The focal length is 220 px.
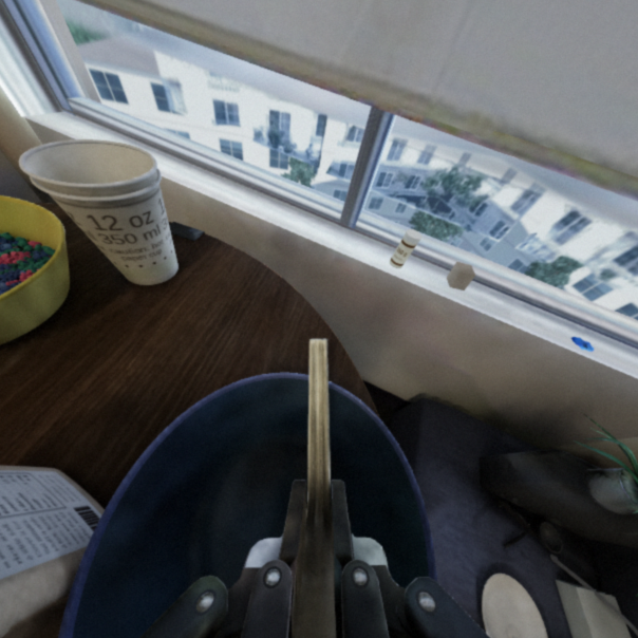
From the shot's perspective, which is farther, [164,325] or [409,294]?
[409,294]

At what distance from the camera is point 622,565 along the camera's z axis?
66.7 centimetres

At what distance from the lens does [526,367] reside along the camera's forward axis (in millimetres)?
739

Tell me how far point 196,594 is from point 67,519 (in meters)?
0.115

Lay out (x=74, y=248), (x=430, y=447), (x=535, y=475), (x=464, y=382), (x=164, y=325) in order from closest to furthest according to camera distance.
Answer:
(x=164, y=325) → (x=74, y=248) → (x=535, y=475) → (x=430, y=447) → (x=464, y=382)

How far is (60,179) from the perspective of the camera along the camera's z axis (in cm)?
20.2

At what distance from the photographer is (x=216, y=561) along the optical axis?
15.5 cm

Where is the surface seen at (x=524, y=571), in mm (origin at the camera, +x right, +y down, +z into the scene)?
(623, 760, 677)

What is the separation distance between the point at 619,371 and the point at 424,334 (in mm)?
520

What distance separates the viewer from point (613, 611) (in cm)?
60.7

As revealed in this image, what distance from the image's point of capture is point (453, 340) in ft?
2.564

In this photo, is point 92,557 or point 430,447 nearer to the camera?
point 92,557

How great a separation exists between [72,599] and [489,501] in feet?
3.567

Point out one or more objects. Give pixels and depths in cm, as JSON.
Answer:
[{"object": "yellow bowl", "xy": [48, 288], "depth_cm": 19.9}, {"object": "off-white disc", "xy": [510, 595], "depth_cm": 63.8}, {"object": "green plant", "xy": [607, 490], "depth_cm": 52.4}, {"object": "block", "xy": [606, 627], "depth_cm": 59.4}, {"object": "white cup", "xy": [122, 183], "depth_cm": 17.6}]

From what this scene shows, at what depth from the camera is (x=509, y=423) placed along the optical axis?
100.9 cm

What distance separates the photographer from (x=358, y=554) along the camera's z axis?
0.273 feet

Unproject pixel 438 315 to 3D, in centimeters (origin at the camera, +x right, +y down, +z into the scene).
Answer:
(40.3, -1.6, 72.6)

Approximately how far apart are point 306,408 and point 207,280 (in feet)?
0.698
